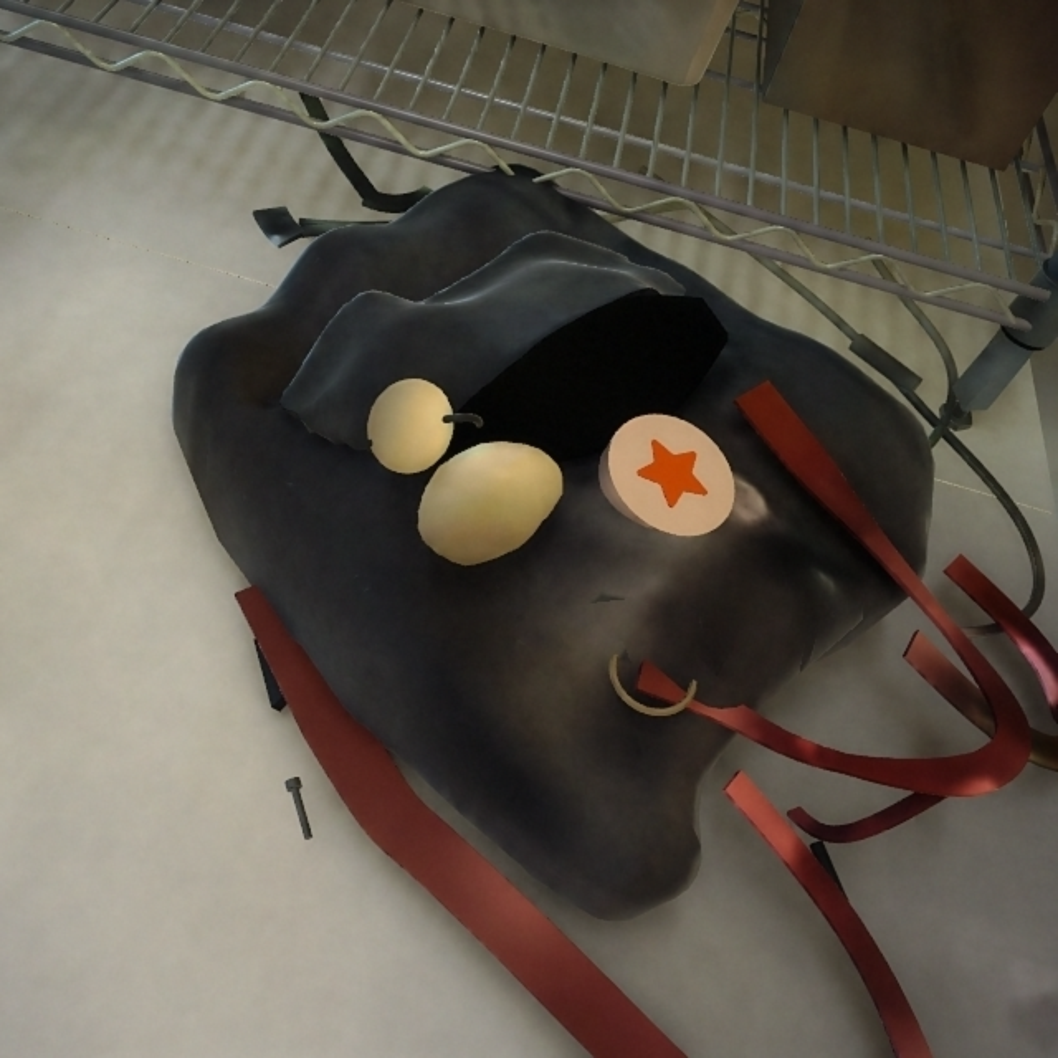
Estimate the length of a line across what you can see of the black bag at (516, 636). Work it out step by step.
Real size: about 32.1 cm
Edge pixels: (330, 780), (861, 370)
Apparent size = sqrt((861 - 330)^2 + (780 - 370)^2) = 671 px
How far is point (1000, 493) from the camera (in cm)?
64.7
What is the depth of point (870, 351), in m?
0.695
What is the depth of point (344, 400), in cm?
41.2
